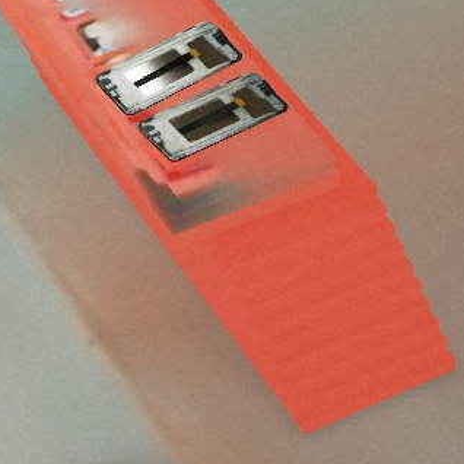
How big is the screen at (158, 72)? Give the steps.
True span ≈ 15.7 cm
Endpoints: (109, 98), (226, 37)
Apparent span = √((226 - 109)² + (98 - 37)²) = 132 px
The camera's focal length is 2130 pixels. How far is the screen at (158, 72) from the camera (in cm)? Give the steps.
Distance = focal length · true span / apparent span = 2130 · 15.7 / 132 = 253.3 cm
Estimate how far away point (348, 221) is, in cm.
231.4
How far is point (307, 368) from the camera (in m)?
2.333
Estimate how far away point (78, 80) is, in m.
2.374
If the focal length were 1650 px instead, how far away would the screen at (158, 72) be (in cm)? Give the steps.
Distance = focal length · true span / apparent span = 1650 · 15.7 / 132 = 196.2 cm
